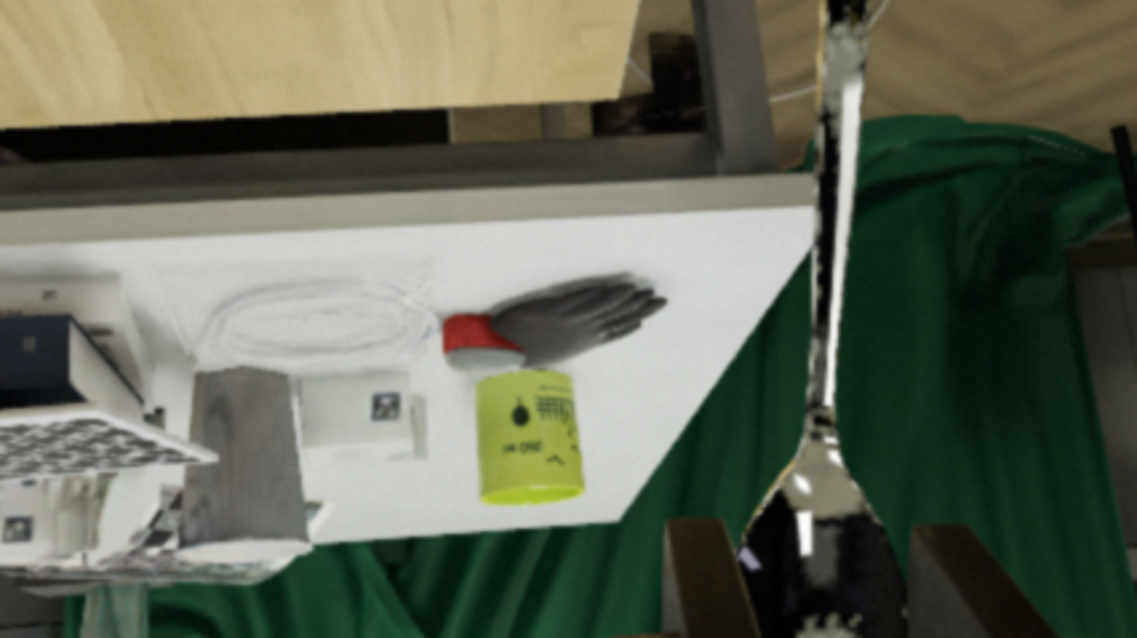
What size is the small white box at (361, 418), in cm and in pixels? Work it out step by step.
Physical size ≈ 8.2 cm
Edge pixels: (301, 422), (410, 415)
Size in the image = √((410 - 301)² + (422 - 415)²) = 109 px
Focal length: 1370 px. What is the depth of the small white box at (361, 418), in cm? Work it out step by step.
Distance from the camera = focal length · physical size / size in the image = 1370 · 8.2 / 109 = 103.1 cm
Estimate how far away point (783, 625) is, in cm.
16.9
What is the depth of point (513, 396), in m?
1.085
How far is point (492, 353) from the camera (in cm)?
93.0
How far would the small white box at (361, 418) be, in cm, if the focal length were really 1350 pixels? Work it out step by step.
Distance from the camera = focal length · physical size / size in the image = 1350 · 8.2 / 109 = 101.6 cm
